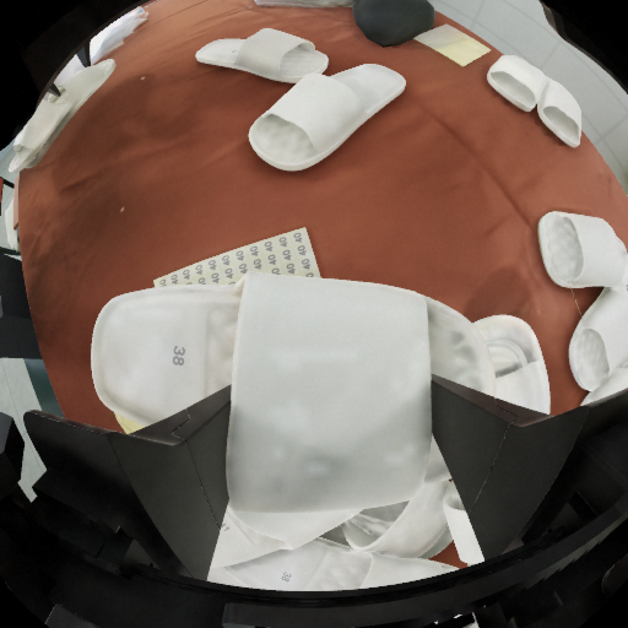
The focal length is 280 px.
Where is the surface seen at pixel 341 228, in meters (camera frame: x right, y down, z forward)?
(0.027, -0.083, 0.265)

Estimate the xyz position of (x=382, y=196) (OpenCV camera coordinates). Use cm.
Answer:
(7.0, -12.1, 27.0)

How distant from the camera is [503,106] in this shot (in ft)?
0.984

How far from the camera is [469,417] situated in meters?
0.071

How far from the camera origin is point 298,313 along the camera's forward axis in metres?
0.095

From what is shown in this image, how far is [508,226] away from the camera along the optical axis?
267mm

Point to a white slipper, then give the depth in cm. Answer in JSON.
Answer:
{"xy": [307, 401], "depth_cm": 8.4}

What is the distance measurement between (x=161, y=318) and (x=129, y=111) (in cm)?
41.3

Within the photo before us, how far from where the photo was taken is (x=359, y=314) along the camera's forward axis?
10.1 cm

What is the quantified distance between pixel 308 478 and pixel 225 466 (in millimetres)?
26

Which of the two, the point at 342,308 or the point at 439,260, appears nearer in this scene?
the point at 342,308

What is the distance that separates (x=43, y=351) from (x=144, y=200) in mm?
240

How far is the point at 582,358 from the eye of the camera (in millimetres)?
235

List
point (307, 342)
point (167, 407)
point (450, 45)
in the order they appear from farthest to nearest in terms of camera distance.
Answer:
point (450, 45)
point (167, 407)
point (307, 342)

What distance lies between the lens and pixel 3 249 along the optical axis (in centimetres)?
54.1

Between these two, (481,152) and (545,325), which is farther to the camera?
(481,152)

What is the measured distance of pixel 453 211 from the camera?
0.269 meters

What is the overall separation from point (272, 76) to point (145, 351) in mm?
380
